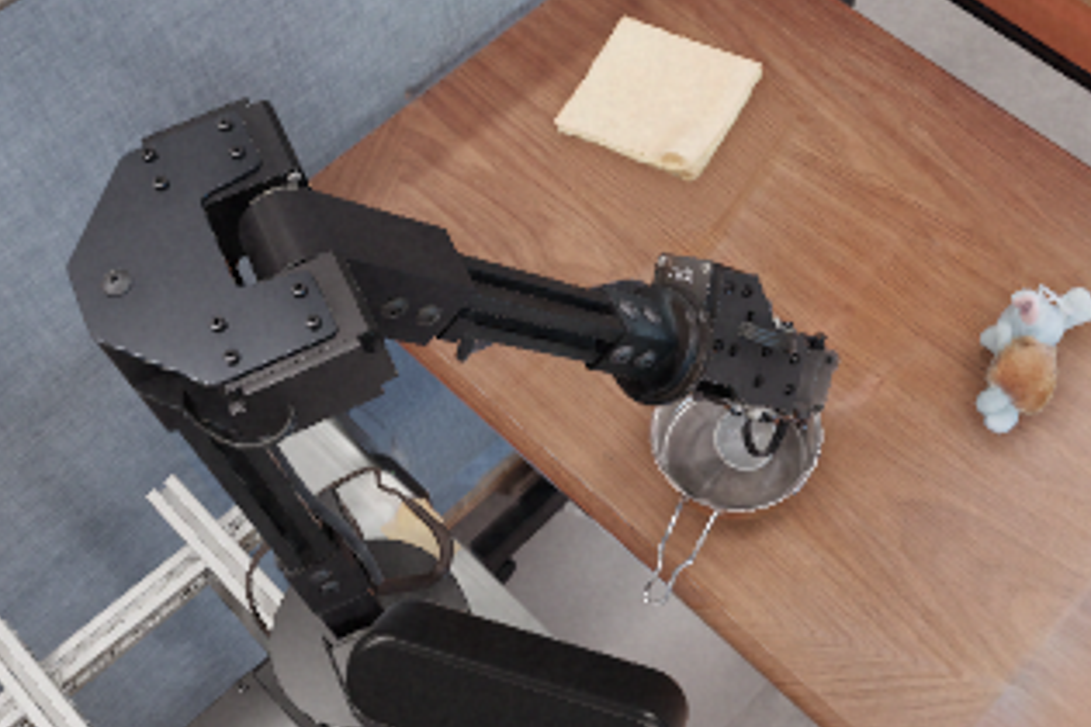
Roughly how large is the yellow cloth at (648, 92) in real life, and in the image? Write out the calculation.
Physical size: about 10.5 cm
Opposite edges: (589, 69), (730, 125)
Size in the image = sqrt((730 - 589)^2 + (125 - 69)^2) = 152 px
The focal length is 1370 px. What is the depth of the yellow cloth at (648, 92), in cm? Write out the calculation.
Distance from the camera = focal length * physical size / size in the image = 1370 * 10.5 / 152 = 94.6 cm
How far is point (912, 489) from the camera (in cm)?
79.4
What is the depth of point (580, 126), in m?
0.908
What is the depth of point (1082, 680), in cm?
74.3
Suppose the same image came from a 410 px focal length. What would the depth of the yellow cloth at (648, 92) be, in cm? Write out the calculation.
Distance from the camera = focal length * physical size / size in the image = 410 * 10.5 / 152 = 28.3 cm
